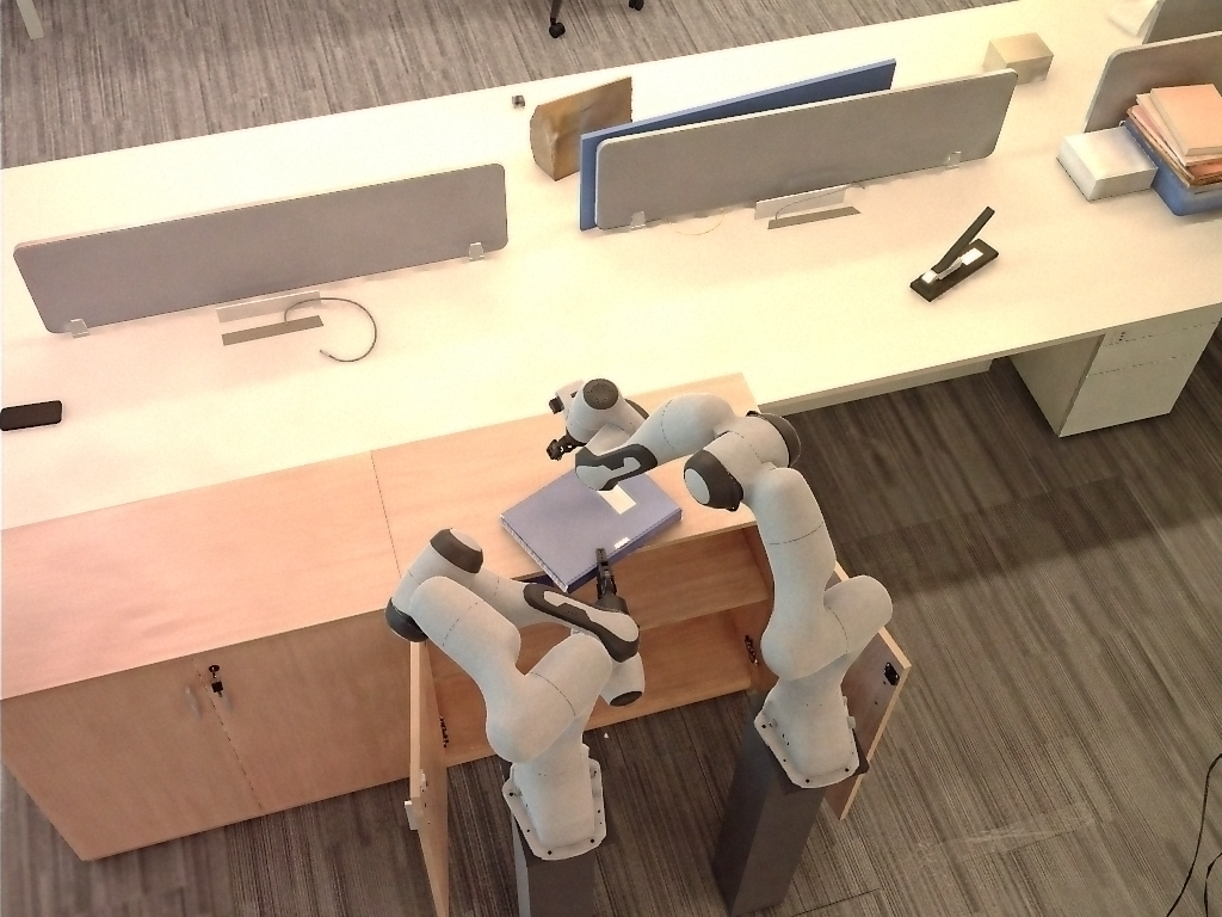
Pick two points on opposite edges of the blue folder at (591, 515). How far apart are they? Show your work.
Physical size ≈ 32.3 cm
Endpoints: (532, 556), (649, 477)
Apparent size = sqrt((649 - 532)^2 + (556 - 477)^2) = 141 px
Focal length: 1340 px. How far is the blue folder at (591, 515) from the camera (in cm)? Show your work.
Depth = focal length * physical size / apparent size = 1340 * 32.3 / 141 = 307.0 cm
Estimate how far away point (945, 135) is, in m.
3.794
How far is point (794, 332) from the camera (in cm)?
350.3
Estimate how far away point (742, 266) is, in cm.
364.2
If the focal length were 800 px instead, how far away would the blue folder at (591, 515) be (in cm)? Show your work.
Depth = focal length * physical size / apparent size = 800 * 32.3 / 141 = 183.3 cm
